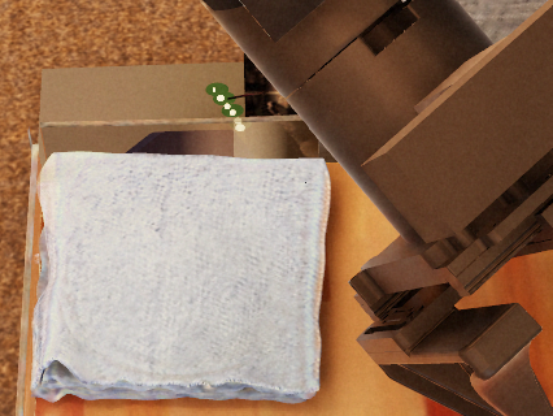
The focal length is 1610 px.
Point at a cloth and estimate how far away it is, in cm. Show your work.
Location: (222, 299)
Opposite edges: (40, 276), (323, 283)
Span in pixels = sqrt((323 - 40)**2 + (283 - 276)**2) = 283 px
Actual span ~ 10.3 cm
Distance = focal length * actual span / span in pixels = 1610 * 10.3 / 283 = 58.6 cm
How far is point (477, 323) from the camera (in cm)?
43.3
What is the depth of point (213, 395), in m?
0.55
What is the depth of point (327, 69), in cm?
44.9
